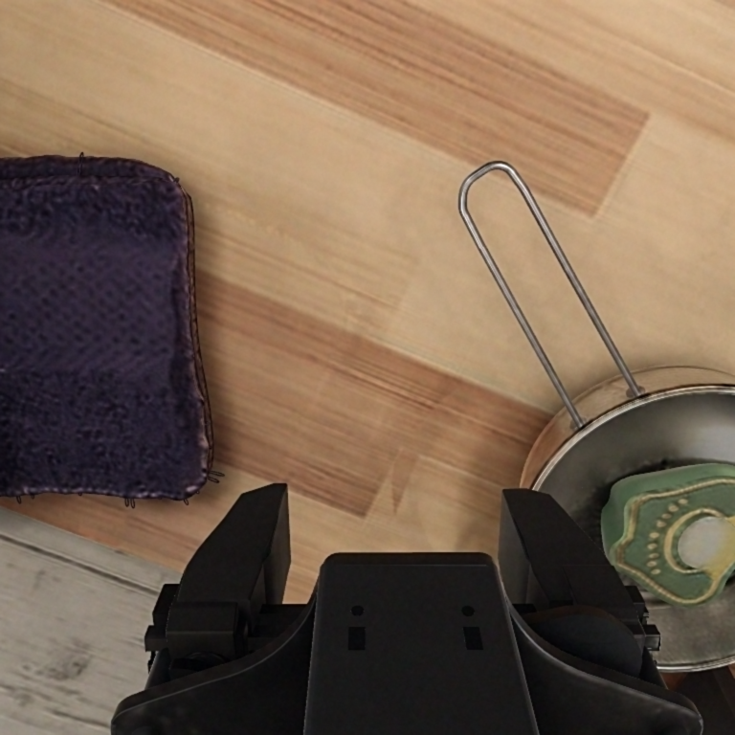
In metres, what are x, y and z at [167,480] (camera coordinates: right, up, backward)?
(-0.062, -0.035, -0.230)

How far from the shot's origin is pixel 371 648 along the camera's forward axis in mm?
97

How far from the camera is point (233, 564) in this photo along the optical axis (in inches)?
5.81

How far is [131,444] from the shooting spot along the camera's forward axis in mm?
226

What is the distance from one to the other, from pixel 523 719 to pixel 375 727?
17 mm

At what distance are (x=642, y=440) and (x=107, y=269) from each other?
6.61 inches

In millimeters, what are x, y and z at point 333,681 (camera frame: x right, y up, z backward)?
(-4, -39, -91)

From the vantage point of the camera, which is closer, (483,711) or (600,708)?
(483,711)

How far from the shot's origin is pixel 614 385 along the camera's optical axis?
0.213m

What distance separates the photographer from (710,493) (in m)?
0.207

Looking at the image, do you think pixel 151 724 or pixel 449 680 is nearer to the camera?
pixel 449 680

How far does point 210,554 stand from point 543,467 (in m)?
0.097

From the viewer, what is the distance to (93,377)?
0.218m

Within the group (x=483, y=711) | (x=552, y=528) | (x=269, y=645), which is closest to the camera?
(x=483, y=711)

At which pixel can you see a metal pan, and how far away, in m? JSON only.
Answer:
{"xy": [666, 407], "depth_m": 0.224}

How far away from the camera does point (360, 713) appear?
8.7cm

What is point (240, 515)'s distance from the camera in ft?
0.548

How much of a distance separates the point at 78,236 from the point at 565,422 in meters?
0.147
